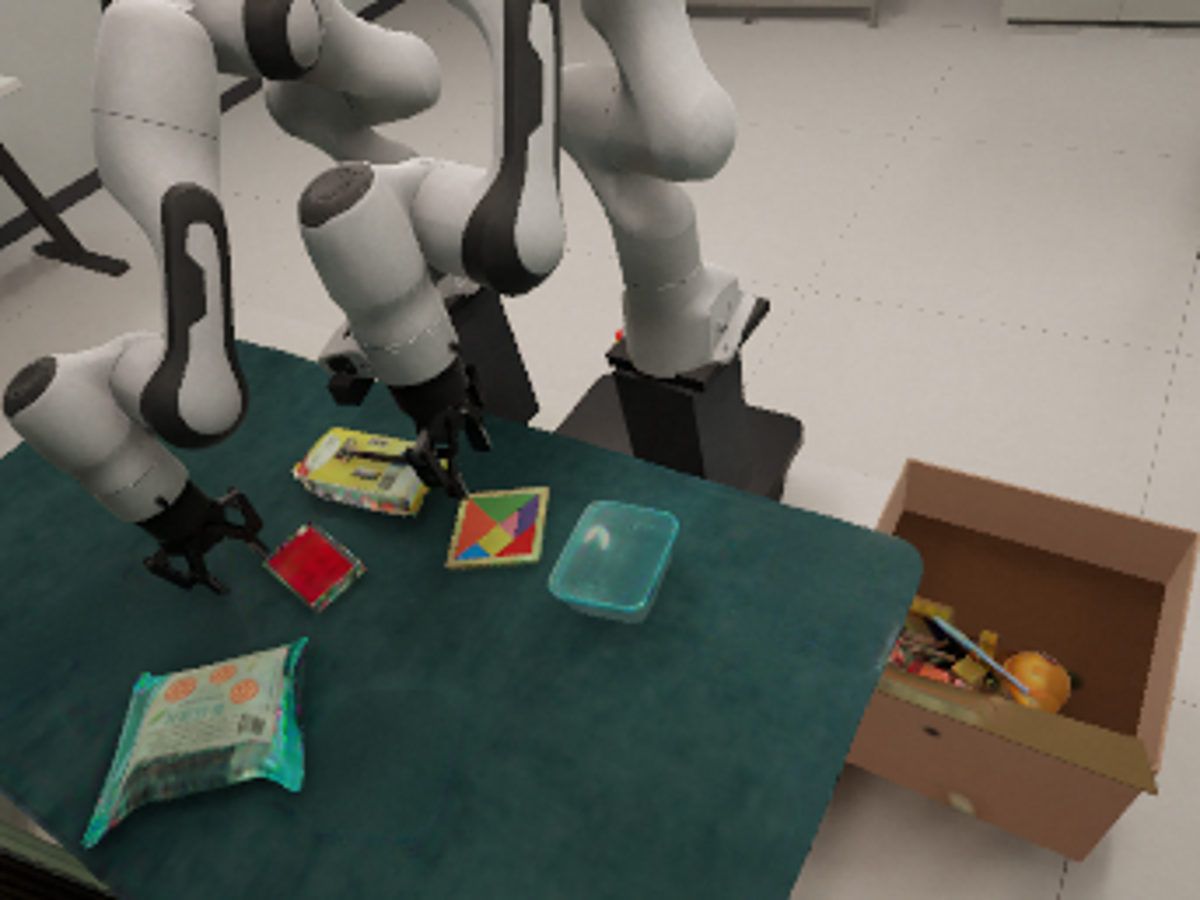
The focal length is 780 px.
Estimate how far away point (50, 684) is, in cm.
97.0
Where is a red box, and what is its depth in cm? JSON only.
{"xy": [302, 565], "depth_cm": 100.4}
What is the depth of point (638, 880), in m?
0.710
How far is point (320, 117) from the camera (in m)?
1.123
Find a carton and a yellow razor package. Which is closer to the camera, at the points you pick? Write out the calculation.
Carton: at (1068, 649), depth ≈ 128.5 cm
Yellow razor package: at (355, 460), depth ≈ 108.1 cm
Depths: 108.1 < 128.5
Closer to the camera: yellow razor package
